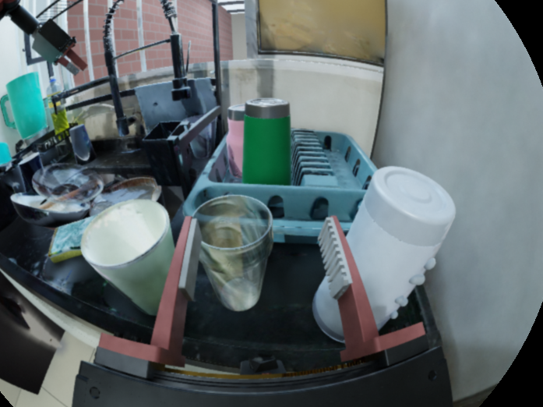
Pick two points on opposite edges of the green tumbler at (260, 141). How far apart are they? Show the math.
Physical size ≈ 7.6 cm
Opposite edges: (243, 141), (291, 141)
Size in the image = 291 − 243 = 48 px
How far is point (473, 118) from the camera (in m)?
0.167
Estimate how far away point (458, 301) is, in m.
0.171
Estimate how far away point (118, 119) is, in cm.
52.1
